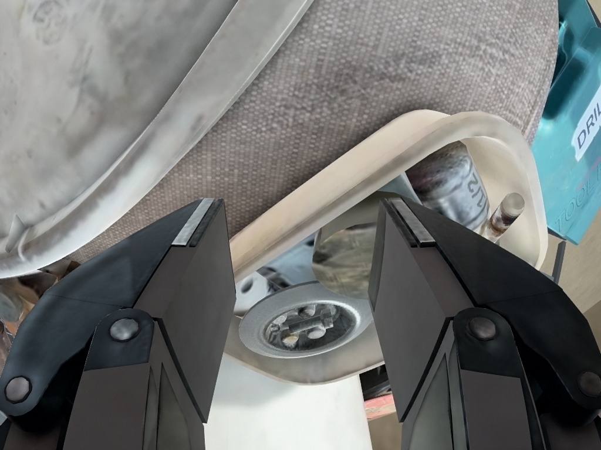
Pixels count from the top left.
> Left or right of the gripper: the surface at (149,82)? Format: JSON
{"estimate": "left"}
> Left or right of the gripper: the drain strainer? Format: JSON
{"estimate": "left"}
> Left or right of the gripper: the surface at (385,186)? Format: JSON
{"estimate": "right"}
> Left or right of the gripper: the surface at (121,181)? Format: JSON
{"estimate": "left"}
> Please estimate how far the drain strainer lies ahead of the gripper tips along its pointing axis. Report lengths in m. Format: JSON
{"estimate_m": 0.044}
